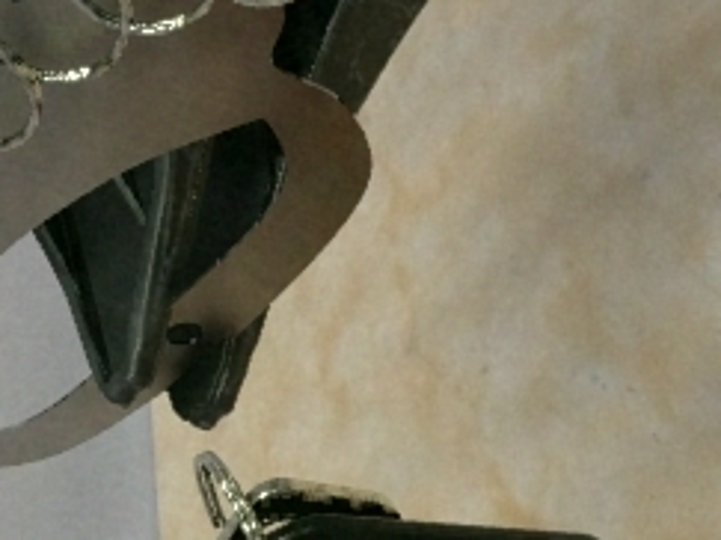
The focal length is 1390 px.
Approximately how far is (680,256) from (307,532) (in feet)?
1.022

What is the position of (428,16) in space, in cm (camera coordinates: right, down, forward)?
(2.7, -10.1, 56.9)

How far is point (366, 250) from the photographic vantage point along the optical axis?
1.876 ft

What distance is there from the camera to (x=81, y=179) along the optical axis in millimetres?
216

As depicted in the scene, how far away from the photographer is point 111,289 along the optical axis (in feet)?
0.849

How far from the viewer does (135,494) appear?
0.730 m

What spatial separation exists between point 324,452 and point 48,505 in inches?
7.84

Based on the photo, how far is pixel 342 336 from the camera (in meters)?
0.573

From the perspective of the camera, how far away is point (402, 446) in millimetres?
526

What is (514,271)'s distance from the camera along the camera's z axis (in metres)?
0.493

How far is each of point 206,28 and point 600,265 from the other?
0.283 meters

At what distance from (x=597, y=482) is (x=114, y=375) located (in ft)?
0.760

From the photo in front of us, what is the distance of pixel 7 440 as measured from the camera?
273 mm

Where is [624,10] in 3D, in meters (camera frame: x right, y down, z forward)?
(0.087, -0.086, 0.475)
